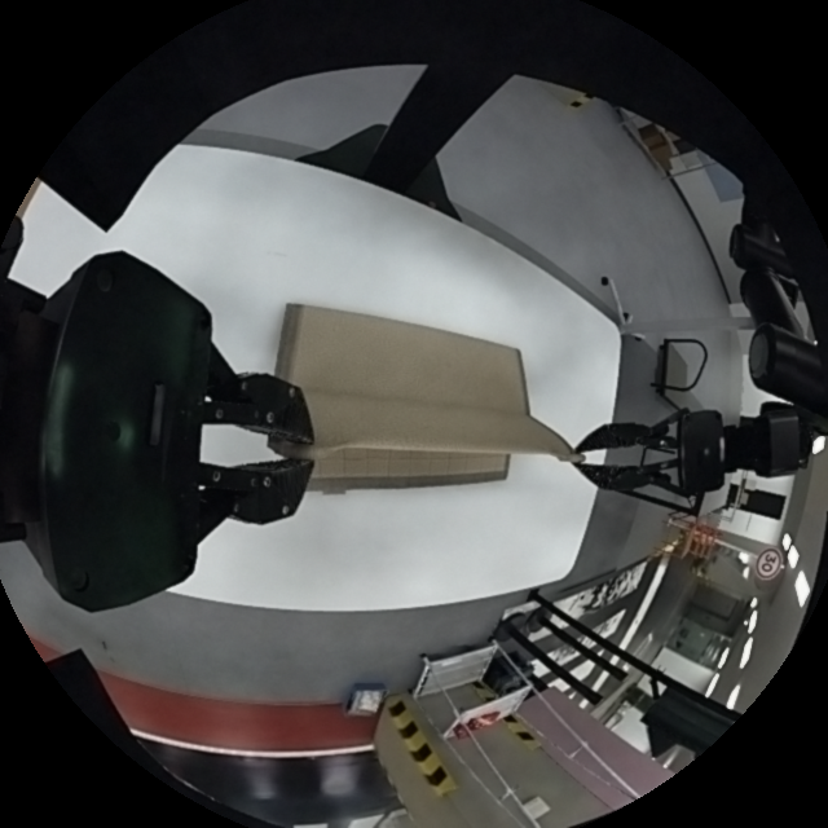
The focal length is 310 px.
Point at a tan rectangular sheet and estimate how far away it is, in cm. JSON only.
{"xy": [369, 370], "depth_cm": 32.8}
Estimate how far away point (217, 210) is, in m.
0.263
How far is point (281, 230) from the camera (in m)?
0.301
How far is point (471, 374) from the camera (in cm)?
39.0
